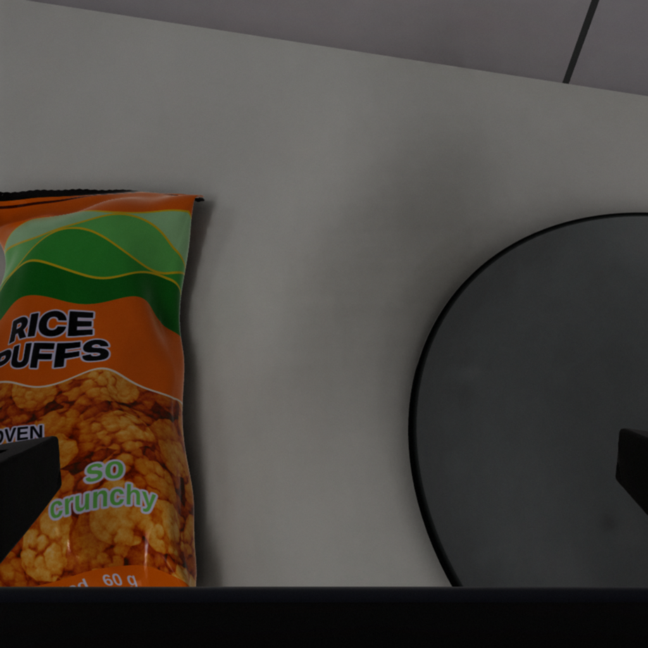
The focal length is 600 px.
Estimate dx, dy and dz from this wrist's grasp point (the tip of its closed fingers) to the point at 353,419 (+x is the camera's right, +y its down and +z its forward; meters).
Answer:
(0.010, 0.019, 0.166)

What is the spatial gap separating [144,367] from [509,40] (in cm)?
29.3

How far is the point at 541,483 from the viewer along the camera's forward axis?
24.3cm

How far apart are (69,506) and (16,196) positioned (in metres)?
0.179

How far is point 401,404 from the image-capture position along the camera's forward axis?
0.268 m

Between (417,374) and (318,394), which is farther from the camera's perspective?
(318,394)

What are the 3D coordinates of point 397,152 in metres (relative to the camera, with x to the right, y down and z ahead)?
(0.041, -0.097, 0.341)

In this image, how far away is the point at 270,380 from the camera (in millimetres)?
277

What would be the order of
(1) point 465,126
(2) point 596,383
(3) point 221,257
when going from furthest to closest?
(1) point 465,126, (3) point 221,257, (2) point 596,383

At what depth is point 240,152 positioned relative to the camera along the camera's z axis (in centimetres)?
34.7

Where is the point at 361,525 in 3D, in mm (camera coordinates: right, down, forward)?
(15, 82, 244)

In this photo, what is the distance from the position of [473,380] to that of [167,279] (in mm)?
146

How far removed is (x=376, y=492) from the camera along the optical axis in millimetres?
250

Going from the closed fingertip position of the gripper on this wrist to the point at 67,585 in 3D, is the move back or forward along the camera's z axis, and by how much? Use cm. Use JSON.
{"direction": "forward", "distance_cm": 10.8}

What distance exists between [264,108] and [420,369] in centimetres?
20.1

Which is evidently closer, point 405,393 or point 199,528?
point 199,528

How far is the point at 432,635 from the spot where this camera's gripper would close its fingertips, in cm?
8.3

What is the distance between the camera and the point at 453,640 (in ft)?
0.059

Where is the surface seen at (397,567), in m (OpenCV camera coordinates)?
(0.029, 0.096, 0.236)

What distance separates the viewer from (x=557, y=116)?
348 millimetres

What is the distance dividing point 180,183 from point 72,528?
19.8 centimetres

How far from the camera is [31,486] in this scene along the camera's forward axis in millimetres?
92

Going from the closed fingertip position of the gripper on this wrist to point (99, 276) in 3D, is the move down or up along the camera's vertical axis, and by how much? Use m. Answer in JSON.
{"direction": "up", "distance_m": 0.044}

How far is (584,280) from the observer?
0.281m

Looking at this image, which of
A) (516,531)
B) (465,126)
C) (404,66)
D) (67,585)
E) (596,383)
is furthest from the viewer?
(404,66)

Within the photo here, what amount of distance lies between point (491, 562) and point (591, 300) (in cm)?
13.0

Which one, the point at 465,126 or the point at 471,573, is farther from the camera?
the point at 465,126
